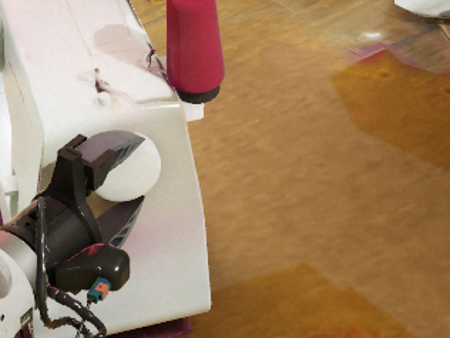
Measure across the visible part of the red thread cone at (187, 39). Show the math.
Real size ≈ 4.7 cm
Endpoints: (166, 39), (220, 39)
Size in the image = 220 - 166 = 54 px
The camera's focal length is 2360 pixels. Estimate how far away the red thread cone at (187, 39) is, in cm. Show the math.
Depth = focal length · real size / size in the image = 2360 · 4.7 / 54 = 205.4 cm
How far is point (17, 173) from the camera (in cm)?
215.7
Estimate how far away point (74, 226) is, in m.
1.971
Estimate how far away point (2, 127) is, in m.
2.352
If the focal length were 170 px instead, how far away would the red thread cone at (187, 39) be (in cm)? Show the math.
Depth = focal length · real size / size in the image = 170 · 4.7 / 54 = 14.8 cm
